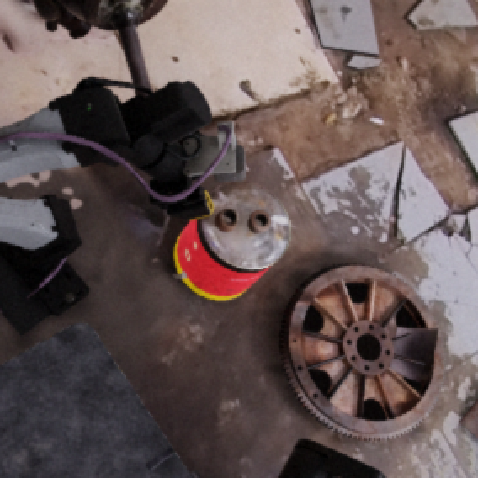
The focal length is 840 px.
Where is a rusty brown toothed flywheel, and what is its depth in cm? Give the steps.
Position in the image: (327, 382)
Opposite edges: (298, 288), (426, 417)
Size in the image = √((426 - 298)² + (417 - 288)²) = 182 px
Real size ≈ 31.9 cm
Distance from the camera = focal length × real size / size in the image = 840 × 31.9 / 182 = 147.2 cm
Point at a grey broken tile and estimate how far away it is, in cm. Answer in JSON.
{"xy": [344, 14], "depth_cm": 176.7}
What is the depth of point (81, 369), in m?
1.08
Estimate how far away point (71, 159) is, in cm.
95.1
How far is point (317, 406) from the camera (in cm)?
138.9
